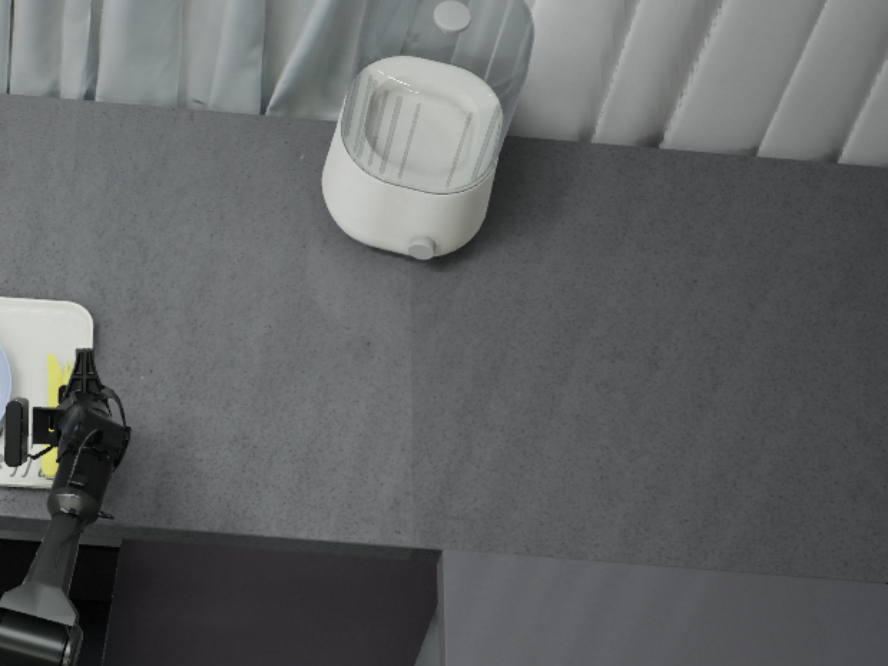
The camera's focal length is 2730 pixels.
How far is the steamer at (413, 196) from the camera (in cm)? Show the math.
Actual size: about 20.7 cm
Opposite edges: (326, 160), (481, 224)
Size in pixels = sqrt((481 - 326)^2 + (224 - 160)^2) = 168 px
Depth = focal length * actual size / size in pixels = 2730 * 20.7 / 168 = 336.4 cm
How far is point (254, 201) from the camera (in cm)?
345.6
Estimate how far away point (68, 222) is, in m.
3.415
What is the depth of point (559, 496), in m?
3.259
